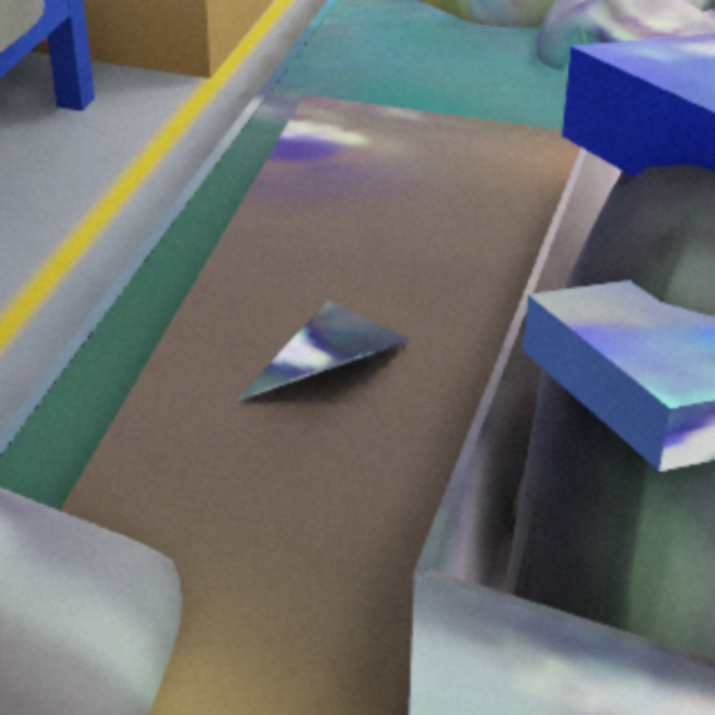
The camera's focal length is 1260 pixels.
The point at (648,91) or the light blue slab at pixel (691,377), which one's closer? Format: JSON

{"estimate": "light blue slab at pixel (691,377)"}

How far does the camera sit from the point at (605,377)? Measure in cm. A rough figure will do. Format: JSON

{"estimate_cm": 27}

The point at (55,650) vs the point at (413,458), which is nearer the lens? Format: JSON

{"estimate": "point at (55,650)"}

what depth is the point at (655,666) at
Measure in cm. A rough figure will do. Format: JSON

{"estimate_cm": 28}

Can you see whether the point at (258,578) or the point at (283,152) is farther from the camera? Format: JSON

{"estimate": "point at (283,152)"}

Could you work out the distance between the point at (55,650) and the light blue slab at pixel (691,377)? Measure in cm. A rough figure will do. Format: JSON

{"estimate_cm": 20}

